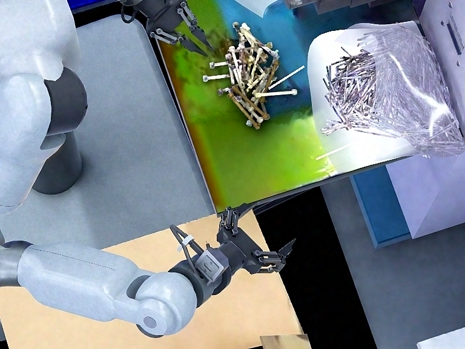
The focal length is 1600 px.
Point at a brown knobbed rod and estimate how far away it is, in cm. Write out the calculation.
Pixel: (257, 125)
Edges: (228, 93), (259, 128)
Size in the image = √((259 − 228)² + (128 − 93)²) = 47 px
Real size ≈ 8.3 cm
Distance = focal length × real size ÷ size in the image = 1600 × 8.3 ÷ 47 = 282.6 cm
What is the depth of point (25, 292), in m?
2.955
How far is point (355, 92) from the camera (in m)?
2.883
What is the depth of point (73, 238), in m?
3.428
